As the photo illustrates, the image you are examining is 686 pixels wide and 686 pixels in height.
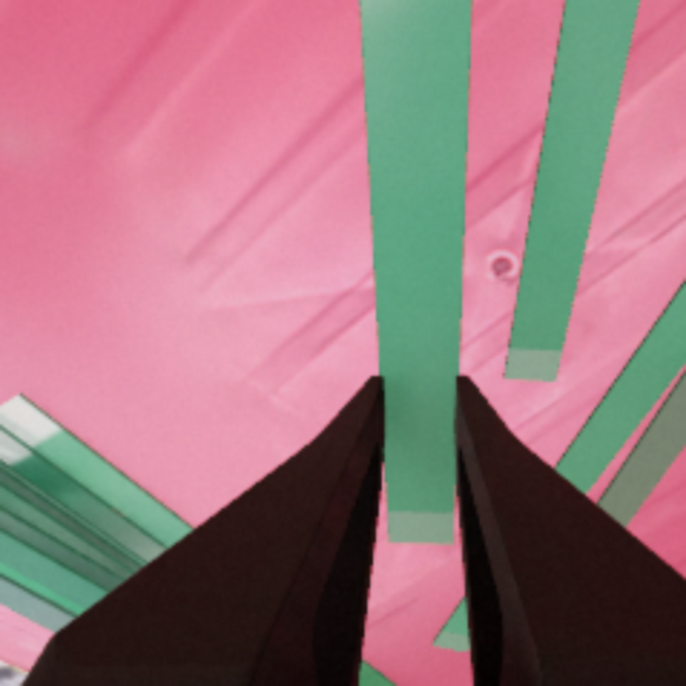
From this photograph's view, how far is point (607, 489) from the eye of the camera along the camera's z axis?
18.8 cm

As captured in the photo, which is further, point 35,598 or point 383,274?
point 35,598

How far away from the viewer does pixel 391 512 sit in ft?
0.468

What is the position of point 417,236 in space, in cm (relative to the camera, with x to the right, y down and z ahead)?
(1.6, -2.2, 9.3)

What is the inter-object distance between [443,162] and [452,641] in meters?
0.250

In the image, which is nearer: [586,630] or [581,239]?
[586,630]

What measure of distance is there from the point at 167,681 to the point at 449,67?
82 mm

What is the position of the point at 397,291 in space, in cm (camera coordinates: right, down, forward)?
(1.3, -1.3, 10.2)

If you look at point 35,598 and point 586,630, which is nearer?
point 586,630

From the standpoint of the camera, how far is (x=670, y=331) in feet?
0.474

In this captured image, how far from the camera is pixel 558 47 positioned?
103 millimetres

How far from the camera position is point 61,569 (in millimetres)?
244

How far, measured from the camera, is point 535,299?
0.146 metres

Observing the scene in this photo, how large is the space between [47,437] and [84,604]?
0.084 metres

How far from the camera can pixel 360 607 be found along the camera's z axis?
98mm

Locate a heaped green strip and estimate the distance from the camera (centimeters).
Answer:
[55,440], 21.3 centimeters

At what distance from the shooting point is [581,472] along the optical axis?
187mm

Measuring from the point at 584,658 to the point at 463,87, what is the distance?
0.252 feet
